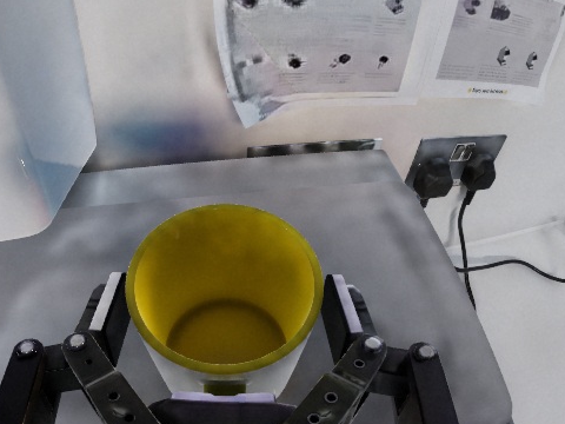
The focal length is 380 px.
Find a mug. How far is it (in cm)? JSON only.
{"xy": [223, 307], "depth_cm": 23.7}
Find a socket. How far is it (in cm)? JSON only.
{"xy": [437, 144], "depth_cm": 39.2}
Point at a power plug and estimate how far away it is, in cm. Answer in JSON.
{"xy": [431, 173], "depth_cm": 40.5}
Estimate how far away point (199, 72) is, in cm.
30.0
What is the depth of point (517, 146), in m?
0.420
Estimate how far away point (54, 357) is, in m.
0.115
